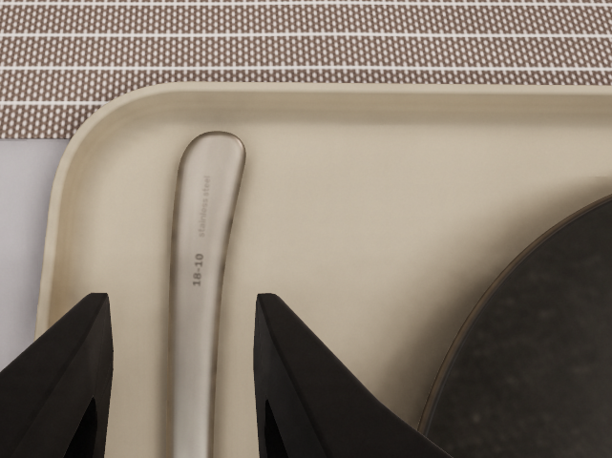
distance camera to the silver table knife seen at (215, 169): 16 cm.
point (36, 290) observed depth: 15 cm.
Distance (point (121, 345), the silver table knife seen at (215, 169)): 5 cm.
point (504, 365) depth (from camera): 14 cm.
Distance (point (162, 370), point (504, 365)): 8 cm.
